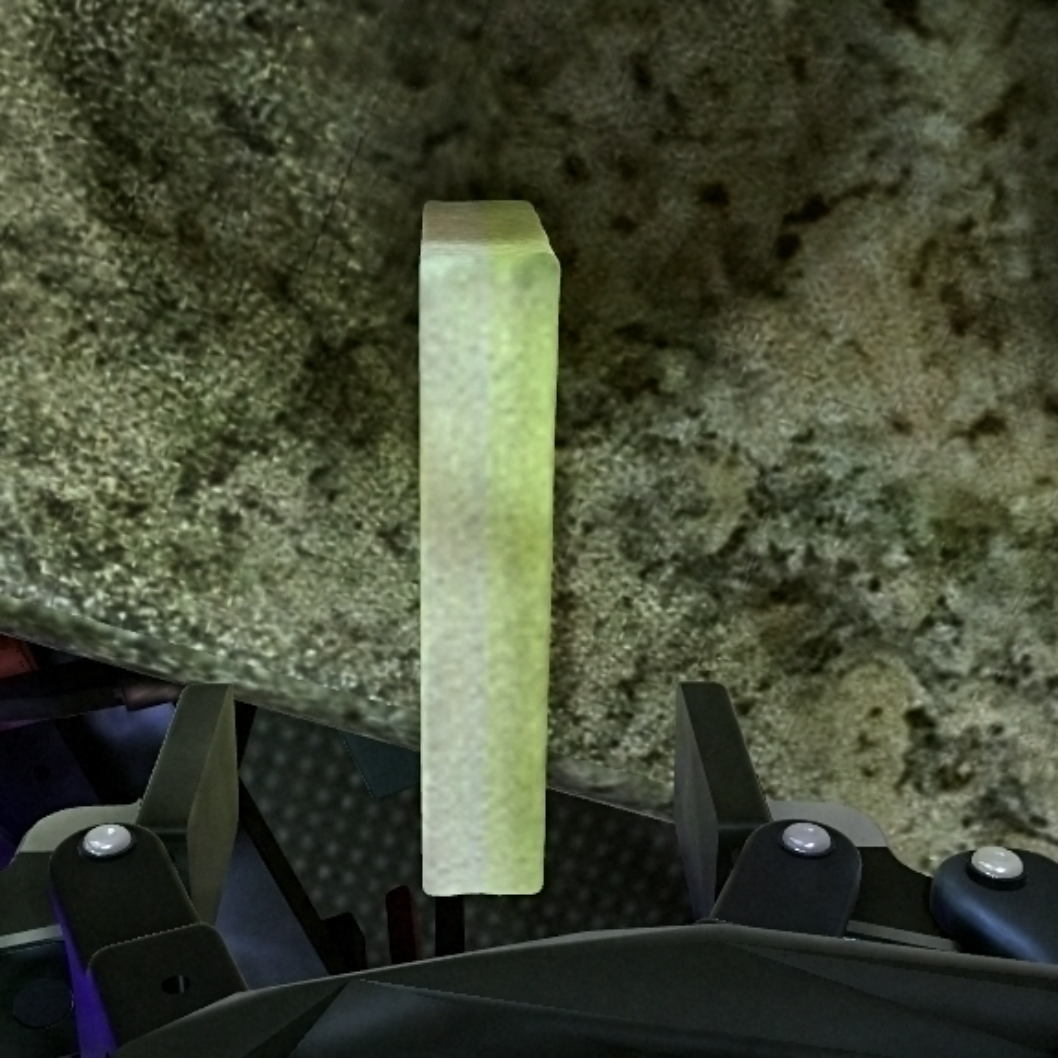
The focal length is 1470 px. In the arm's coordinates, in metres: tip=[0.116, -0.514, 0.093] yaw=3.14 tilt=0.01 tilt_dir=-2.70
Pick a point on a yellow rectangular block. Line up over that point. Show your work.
Yellow rectangular block: at (469, 399)
Going straight down, the gripper lands at: (457, 613)
Gap right in the picture ≈ 0.002 m
Gap up in the picture ≈ 0.036 m
Picture right, in the arm's axes = (cos(yaw), sin(yaw)) = (cos(3.14), sin(3.14)) = (-1.000, 0.002)
Picture up, in the arm's axes = (-sin(yaw), cos(yaw)) = (-0.002, -1.000)
Move = gap right × picture right + gap up × picture up = 0.002 × (-1.000, 0.002) + 0.036 × (-0.002, -1.000) = (-0.002, -0.036) m
Target = tip + move = (0.116, -0.514) + (-0.002, -0.036) = (0.114, -0.550) m
Distance to move = √((-0.002)² + (-0.036)²) = 0.036 m
Lined up before the move (within 0.02 m)? 0.036 ≥ 0.02, so no
